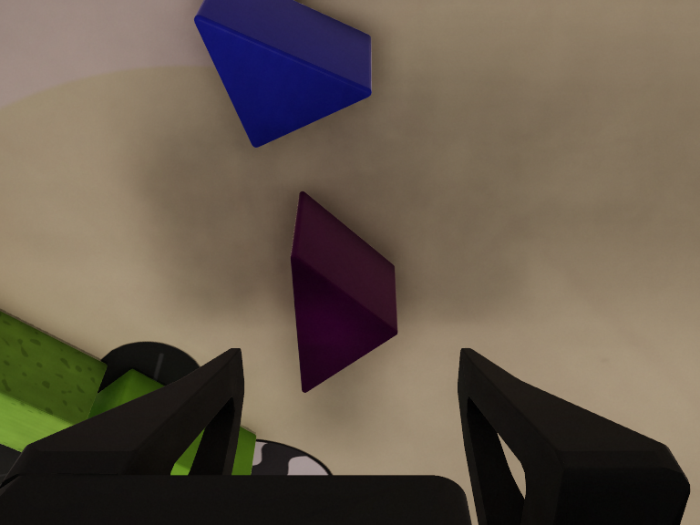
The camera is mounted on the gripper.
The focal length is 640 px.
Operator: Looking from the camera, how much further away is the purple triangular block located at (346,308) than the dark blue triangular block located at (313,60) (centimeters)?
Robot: 4.3 cm.
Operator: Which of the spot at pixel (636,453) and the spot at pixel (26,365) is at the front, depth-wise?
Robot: The spot at pixel (636,453).
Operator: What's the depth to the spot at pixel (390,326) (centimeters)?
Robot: 17.4 cm.
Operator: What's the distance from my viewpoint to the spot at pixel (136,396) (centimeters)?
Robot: 22.7 cm.
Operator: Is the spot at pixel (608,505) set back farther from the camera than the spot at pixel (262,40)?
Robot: No.
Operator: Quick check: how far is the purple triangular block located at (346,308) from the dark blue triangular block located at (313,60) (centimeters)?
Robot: 6.8 cm.
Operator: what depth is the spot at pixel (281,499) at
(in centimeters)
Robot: 9.3 cm.
